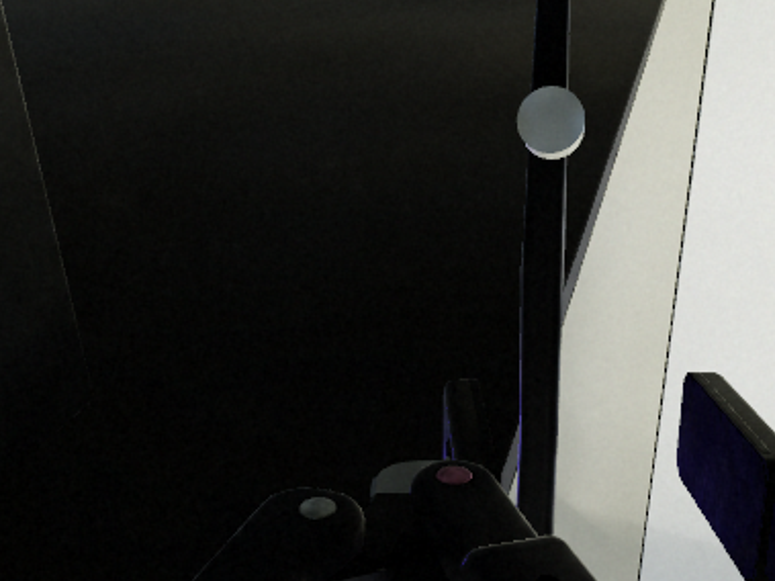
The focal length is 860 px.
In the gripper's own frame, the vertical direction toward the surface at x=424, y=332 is down.
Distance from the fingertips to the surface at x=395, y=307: 0.163 m.
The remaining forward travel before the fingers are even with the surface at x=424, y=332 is 0.138 m.
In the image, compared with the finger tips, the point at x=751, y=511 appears lower.
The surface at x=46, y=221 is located 0.159 m from the end effector's fingertips.
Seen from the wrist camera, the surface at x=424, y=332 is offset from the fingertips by 0.024 m to the left.
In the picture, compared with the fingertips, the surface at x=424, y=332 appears higher.
